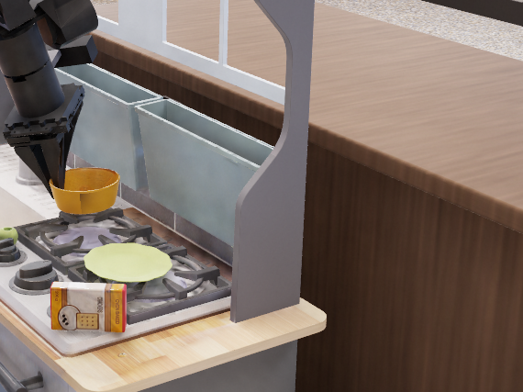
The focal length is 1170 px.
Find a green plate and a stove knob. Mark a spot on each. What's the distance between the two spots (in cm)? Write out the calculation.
Green plate: pixel (131, 262), depth ~ 127.8 cm
Stove knob: pixel (24, 275), depth ~ 125.5 cm
Difference across the image ~ 11.4 cm
Depth difference = 127.8 - 125.5 = 2.3 cm
Distance = sqrt(difference across the image**2 + depth difference**2) = sqrt(11.4**2 + 2.3**2) = 11.6 cm
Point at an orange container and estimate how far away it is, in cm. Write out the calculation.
Position in the image: (84, 183)
Edges: (51, 190), (117, 190)
Apparent size = 117 - 51 = 66 px
Real size ~ 7.6 cm
Distance from the camera = focal length * real size / apparent size = 1170 * 7.6 / 66 = 134.7 cm
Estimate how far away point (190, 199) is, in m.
1.345
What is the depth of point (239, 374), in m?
1.249
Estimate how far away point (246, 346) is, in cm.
117.9
